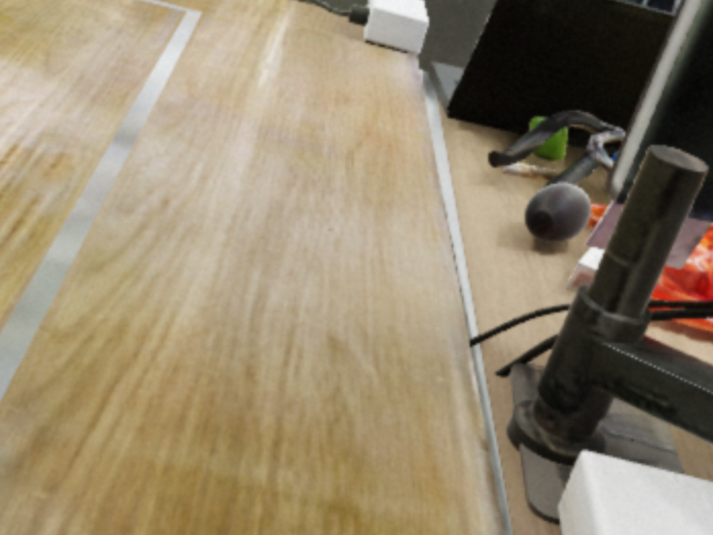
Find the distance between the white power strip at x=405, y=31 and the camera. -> 141.8 centimeters.
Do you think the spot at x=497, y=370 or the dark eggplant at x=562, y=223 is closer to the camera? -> That would be the spot at x=497, y=370.
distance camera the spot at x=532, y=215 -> It's roughly 102.6 centimeters from the lens.
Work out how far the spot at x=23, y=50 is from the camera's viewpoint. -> Roughly 105.0 centimeters.
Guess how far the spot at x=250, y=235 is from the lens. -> It's 79.6 centimeters away.
